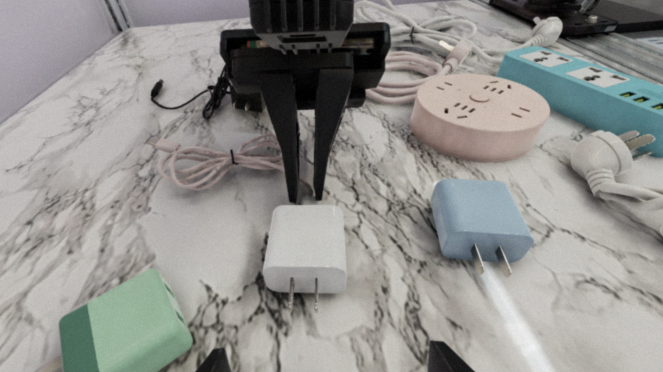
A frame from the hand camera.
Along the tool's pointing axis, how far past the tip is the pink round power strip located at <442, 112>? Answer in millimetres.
approximately 180 mm
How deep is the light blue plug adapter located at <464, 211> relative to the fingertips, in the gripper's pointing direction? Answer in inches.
approximately 3.4 in
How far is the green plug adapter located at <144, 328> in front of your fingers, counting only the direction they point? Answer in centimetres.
approximately 2.9 cm
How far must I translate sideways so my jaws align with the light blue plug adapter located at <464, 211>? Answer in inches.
3.2 in right
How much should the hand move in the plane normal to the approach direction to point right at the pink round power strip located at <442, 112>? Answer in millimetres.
101 mm right / 42 mm up
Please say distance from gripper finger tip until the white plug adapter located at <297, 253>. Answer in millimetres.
approximately 62 mm
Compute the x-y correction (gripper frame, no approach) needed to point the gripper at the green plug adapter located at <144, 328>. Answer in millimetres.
78 mm left / 24 mm down
